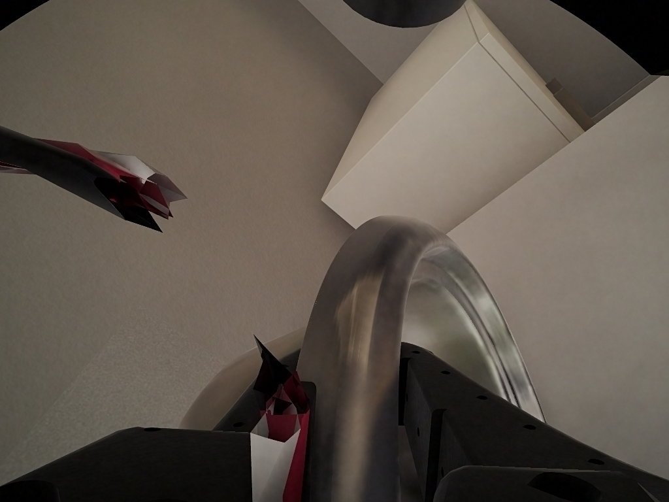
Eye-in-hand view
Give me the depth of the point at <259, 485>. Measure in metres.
0.017 m
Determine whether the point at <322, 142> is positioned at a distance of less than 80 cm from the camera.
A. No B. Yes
A
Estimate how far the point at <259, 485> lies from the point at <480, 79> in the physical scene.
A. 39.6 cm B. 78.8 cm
B
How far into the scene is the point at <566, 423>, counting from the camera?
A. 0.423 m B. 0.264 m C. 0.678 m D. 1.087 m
B
